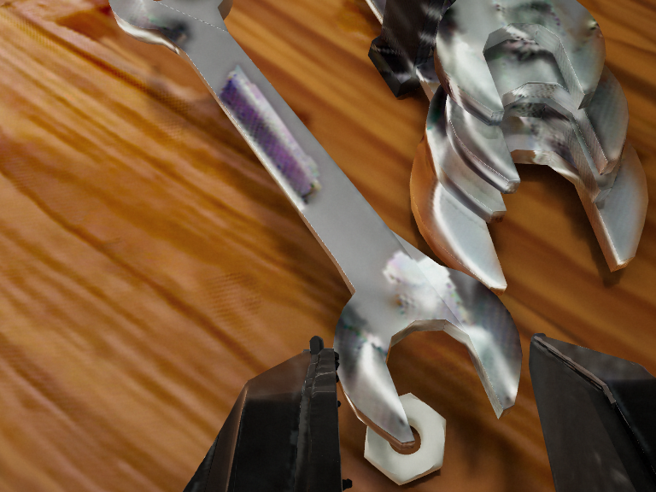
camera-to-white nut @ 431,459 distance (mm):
133
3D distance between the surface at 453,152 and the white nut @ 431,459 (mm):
63
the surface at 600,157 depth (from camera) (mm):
137
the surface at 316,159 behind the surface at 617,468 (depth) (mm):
61
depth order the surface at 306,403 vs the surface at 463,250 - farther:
surface at 463,250
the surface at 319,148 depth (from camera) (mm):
130
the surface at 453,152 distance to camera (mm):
147
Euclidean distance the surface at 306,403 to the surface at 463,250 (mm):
78
